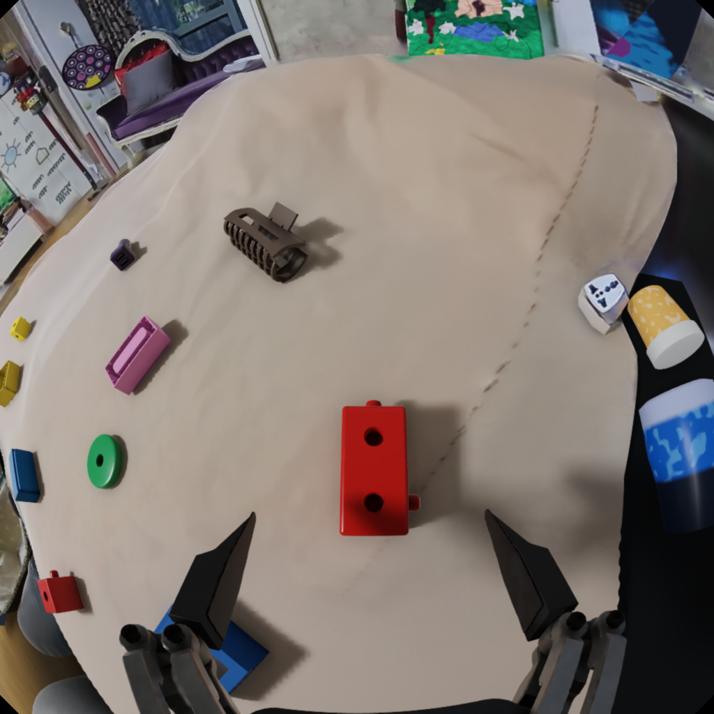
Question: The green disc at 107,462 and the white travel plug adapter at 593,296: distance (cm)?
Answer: Around 43.7 cm.

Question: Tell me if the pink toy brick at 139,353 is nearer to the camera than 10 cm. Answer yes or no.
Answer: No.

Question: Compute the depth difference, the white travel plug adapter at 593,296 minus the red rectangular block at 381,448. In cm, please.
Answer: Around 6.8 cm.

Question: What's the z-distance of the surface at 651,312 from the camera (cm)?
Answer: Around 23.0 cm.

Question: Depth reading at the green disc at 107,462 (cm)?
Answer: Around 22.0 cm.

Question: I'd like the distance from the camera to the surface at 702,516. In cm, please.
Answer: Around 13.2 cm.

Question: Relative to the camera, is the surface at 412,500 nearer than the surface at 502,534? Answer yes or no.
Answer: No.

